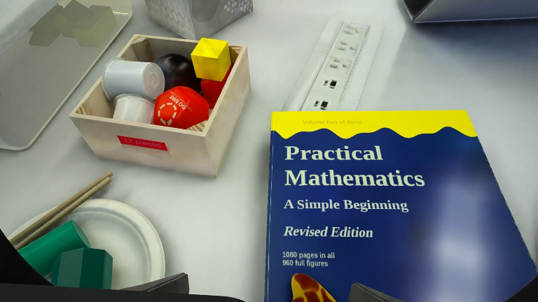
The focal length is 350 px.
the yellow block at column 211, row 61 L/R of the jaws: left
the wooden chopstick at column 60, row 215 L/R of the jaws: left
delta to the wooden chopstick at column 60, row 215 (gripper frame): left: 18.2 cm, then down: 6.5 cm, then forward: 11.9 cm
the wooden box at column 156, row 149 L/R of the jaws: left
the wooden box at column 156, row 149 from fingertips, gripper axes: left: 11.2 cm, then down: 3.0 cm, then forward: 17.4 cm
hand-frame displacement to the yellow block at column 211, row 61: left: 6.7 cm, then up: 3.6 cm, then forward: 23.8 cm
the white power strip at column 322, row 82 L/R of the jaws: right
